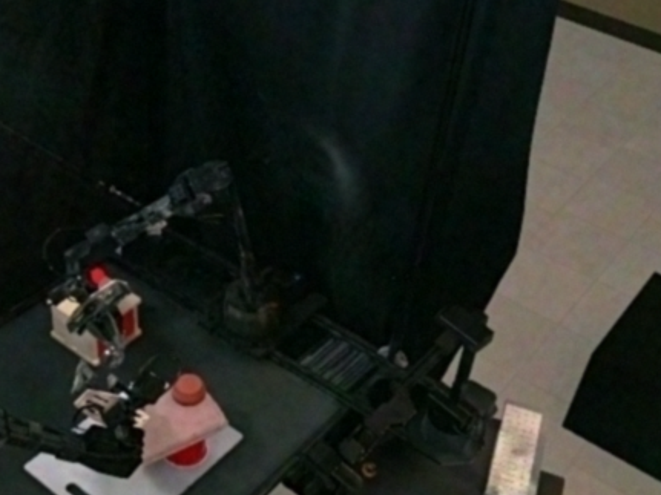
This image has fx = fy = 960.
Query: How much is the distance from point (624, 377) to the whitish rectangular block seen at (526, 426)? Tell me briefly.
Result: Best guess: 0.63 metres.
Query: Measure point (121, 183) to point (520, 425), straight line. Tell me briefly.
Result: The distance is about 1.17 metres.
Query: Depth reading at point (520, 425)? Tell me briefly.
Result: Close to 2.43 metres.
Query: Need depth of point (416, 267) from the camera. Tell me briefly.
Result: Maybe 2.04 metres.
Query: The whitish rectangular block seen at (526, 426) is how far from the camera? Tell me briefly.
Result: It's roughly 2.43 metres from the lens.
